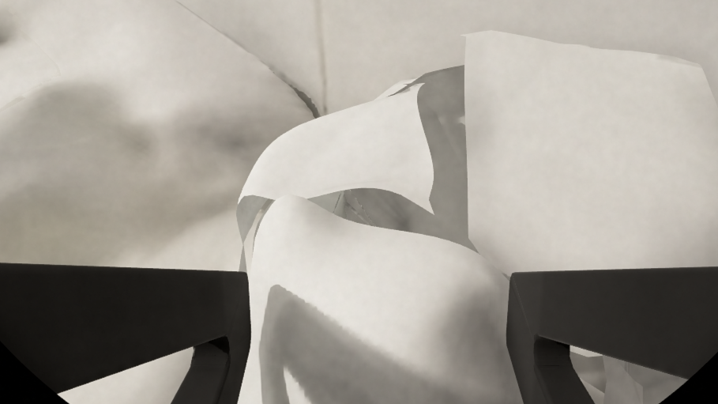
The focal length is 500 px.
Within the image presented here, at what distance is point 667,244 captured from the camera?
0.12 meters

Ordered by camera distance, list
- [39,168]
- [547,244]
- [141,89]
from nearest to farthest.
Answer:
1. [547,244]
2. [39,168]
3. [141,89]

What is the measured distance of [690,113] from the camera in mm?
128

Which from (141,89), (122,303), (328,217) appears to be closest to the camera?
(122,303)

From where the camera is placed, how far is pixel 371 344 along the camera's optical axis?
7.9 centimetres

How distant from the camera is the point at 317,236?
0.10 metres

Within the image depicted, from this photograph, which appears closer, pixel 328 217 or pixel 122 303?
pixel 122 303

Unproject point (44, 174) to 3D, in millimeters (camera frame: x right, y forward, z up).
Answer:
(-142, 230, 13)

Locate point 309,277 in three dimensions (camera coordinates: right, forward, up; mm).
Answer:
(-9, 93, -14)

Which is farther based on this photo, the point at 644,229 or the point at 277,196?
the point at 277,196

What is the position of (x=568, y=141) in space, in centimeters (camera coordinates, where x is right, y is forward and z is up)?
(5.2, 12.6, 1.5)

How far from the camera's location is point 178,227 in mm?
281

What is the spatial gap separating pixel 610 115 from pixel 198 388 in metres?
0.11

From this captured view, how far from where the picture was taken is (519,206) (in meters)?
0.13

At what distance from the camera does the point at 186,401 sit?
0.07m

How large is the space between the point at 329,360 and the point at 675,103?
112 mm

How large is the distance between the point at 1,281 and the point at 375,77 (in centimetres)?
27.8

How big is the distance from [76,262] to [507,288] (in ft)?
0.70

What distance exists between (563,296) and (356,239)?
0.04m

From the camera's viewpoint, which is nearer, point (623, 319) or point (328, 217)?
point (623, 319)

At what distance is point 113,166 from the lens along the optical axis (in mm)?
260

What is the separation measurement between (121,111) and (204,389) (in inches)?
9.11

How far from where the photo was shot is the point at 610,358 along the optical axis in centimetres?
9.2
